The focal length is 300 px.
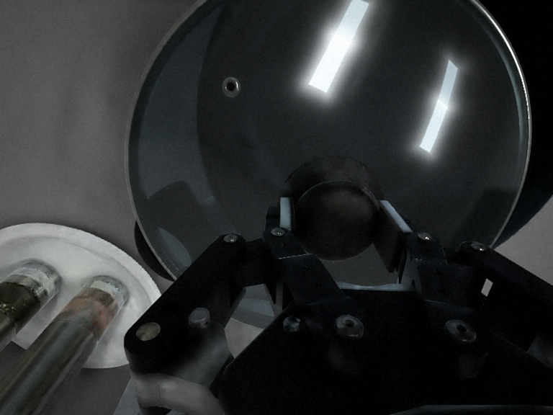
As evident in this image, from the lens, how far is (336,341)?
0.220 ft

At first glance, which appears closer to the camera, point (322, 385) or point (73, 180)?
point (322, 385)

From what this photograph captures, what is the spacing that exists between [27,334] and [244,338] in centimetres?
30.1

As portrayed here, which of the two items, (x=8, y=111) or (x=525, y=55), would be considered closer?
(x=525, y=55)

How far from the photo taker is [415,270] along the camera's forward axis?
0.10 m

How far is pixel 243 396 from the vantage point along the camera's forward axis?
6.4cm

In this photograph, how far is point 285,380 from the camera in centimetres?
6.7

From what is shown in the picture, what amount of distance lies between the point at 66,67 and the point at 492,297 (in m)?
0.35

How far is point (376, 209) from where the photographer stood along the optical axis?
0.490 feet

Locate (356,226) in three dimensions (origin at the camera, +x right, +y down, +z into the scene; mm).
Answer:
(39, 9, 148)

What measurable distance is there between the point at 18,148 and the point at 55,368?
214 mm

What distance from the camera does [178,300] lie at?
3.41 inches

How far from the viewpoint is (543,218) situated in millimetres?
331

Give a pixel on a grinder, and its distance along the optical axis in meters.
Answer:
[27,282], 0.338 meters

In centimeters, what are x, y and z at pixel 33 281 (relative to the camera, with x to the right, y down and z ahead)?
(-27.3, 8.3, 34.3)

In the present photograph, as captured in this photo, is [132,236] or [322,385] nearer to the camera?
[322,385]

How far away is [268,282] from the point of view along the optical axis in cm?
12.4

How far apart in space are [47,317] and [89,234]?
0.569 feet
